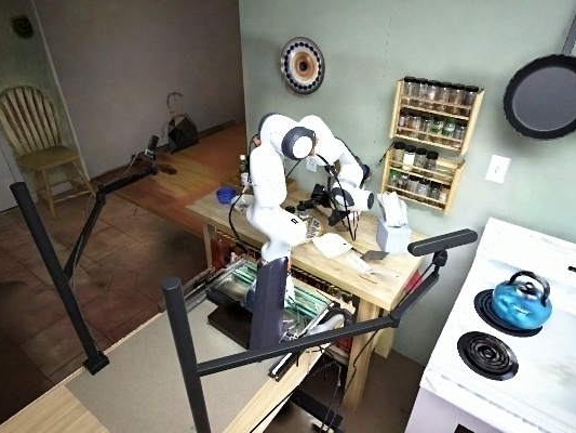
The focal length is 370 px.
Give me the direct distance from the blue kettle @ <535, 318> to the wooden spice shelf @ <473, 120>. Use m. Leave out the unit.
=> 0.76
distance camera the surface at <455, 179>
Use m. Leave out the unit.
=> 1.51
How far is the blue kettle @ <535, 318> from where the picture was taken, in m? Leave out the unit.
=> 1.27
